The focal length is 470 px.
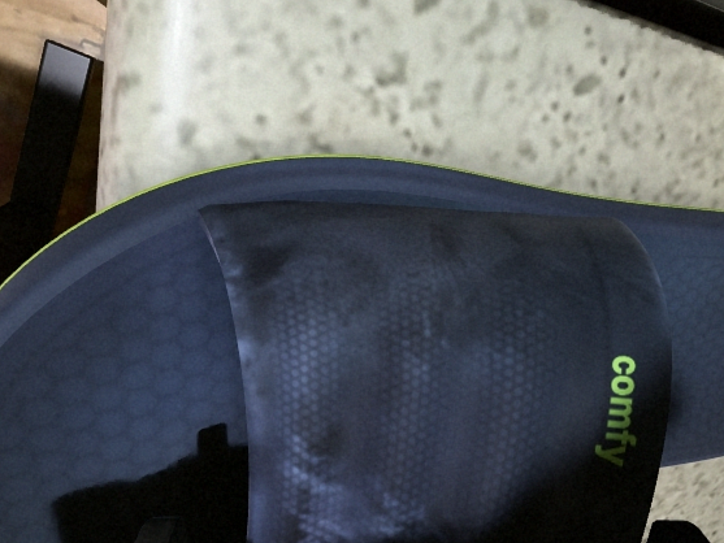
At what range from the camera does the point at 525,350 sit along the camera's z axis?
0.082m

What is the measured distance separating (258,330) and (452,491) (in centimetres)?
4.3

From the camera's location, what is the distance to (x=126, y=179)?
0.108 metres

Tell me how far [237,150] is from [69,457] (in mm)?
77

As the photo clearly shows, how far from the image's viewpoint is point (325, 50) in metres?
0.108

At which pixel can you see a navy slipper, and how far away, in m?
(330, 363), 0.081 m

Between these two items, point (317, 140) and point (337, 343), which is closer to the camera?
point (337, 343)

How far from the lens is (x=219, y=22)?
10.0cm

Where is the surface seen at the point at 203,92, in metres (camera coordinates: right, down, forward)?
(-0.036, -0.040, 0.104)

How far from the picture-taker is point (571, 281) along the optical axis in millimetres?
92

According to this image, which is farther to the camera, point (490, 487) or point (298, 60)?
point (298, 60)

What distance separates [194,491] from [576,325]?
9.9 centimetres

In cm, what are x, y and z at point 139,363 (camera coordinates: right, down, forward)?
(-4.8, 2.0, 10.0)

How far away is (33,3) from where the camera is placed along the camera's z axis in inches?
29.71

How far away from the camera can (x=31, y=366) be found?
0.088 m

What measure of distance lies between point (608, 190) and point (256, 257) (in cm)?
11.4

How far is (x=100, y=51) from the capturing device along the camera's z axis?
2.644 feet

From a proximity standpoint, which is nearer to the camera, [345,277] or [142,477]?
[345,277]
